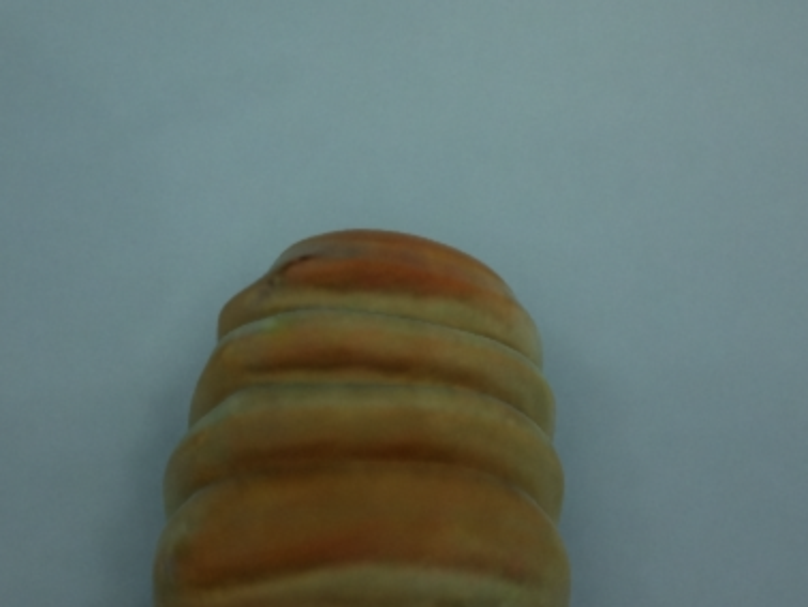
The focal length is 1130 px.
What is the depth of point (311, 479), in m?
0.165
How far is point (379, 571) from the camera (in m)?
0.155
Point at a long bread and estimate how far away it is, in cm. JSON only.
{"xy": [334, 407], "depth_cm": 17.2}
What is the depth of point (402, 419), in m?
0.172
